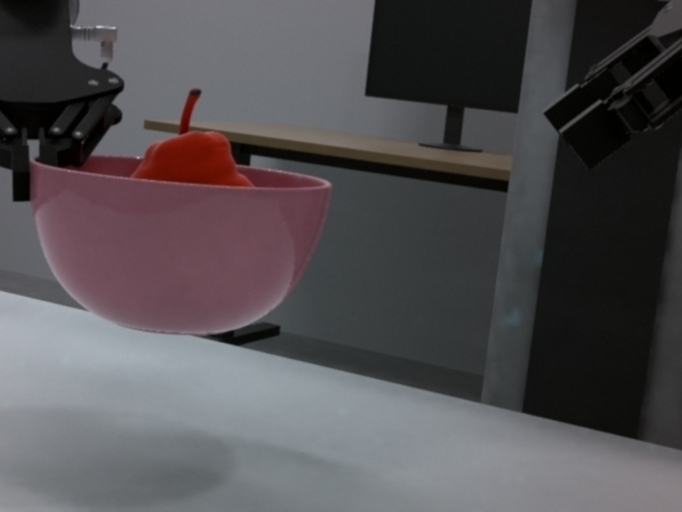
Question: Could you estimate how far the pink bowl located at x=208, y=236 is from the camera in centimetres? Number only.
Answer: 53.9

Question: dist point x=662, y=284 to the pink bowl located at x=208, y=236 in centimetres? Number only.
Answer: 50.0

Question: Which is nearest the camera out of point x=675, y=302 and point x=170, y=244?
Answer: point x=170, y=244

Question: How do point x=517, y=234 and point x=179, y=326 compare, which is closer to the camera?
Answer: point x=179, y=326

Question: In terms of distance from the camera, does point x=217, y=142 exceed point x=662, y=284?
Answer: no

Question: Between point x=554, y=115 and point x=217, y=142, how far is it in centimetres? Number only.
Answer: 15.4

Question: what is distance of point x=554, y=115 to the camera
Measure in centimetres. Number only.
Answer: 54.8

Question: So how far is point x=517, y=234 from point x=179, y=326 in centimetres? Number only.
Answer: 47.0

